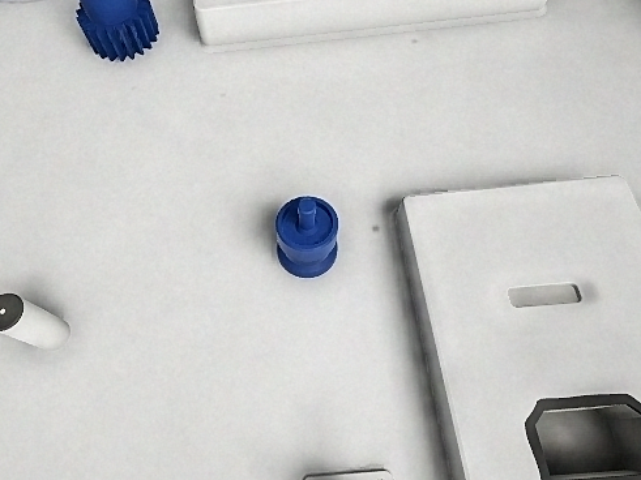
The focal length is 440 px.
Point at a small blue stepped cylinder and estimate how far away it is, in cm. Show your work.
Location: (299, 225)
Opposite edges: (277, 236), (336, 236)
Size in pixels = 336 - 277 = 59 px
Actual size ≈ 1.3 cm
Distance from the camera = focal length · actual size / size in pixels = 440 · 1.3 / 59 = 9.7 cm
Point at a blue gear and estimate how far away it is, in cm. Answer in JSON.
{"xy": [111, 33], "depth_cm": 13.0}
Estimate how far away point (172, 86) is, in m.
0.13
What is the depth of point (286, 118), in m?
0.12
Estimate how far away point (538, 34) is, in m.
0.13
